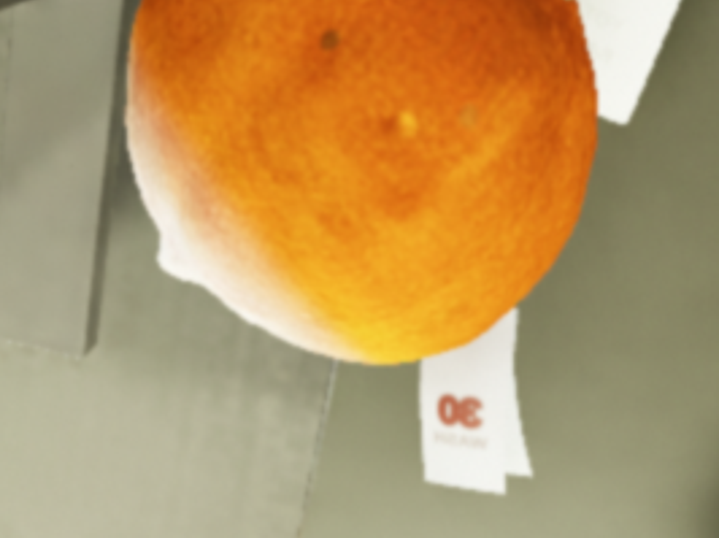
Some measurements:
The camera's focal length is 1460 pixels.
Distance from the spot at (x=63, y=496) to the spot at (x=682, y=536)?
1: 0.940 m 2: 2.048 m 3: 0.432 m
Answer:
1
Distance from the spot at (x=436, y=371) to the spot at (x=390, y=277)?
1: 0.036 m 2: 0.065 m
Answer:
1
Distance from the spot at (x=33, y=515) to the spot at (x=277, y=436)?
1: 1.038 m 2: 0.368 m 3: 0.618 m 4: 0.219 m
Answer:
4
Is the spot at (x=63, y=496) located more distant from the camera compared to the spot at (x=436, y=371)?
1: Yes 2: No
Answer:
1
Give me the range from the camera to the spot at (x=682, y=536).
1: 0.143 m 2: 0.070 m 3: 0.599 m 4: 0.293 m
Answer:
4
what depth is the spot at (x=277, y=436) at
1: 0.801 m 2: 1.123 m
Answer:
2
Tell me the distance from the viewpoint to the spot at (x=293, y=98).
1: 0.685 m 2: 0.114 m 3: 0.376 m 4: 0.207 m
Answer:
4
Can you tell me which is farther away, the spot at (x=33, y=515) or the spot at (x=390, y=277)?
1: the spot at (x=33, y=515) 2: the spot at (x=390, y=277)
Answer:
1
